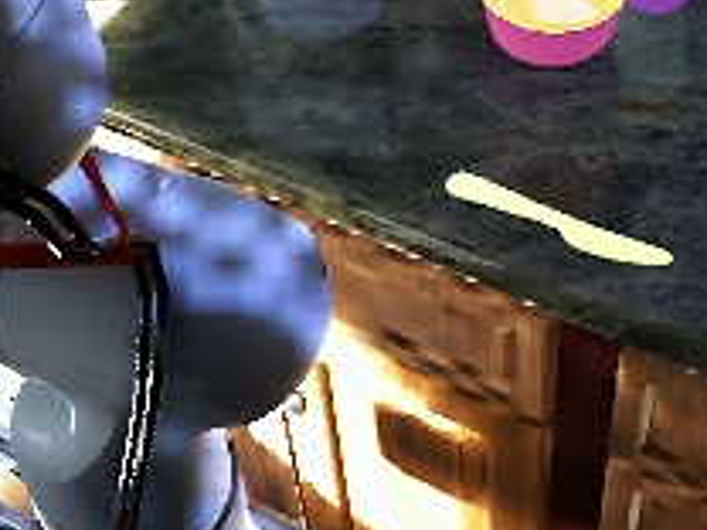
**Question:** The point at x=487, y=348 vs the point at x=32, y=426: how much deeper into the scene is the first (cm)?
**Answer:** 39.0 centimeters.

**Question:** How far is the point at x=423, y=450 from me, looking through this camera (cm)?
**Answer:** 129.6 centimeters.

**Question:** From the camera, how far is the point at x=477, y=304 (cm)?
**Answer:** 107.0 centimeters.

**Question:** Is the point at x=164, y=178 located more distant from the camera compared to the point at x=378, y=514?
**Answer:** No.

**Question:** How far apart are the point at x=164, y=178 and the point at x=487, y=348 in real space, point to point (cm)?
**Answer:** 53.6 centimeters.

**Question:** Say the depth of the point at x=351, y=297. (Unit: cm)
**Answer:** 116.6 centimeters.

**Question:** If I drew a straight line from the point at x=423, y=450 to the point at x=351, y=297, how long would it be (cm)?
**Answer:** 20.4 centimeters.

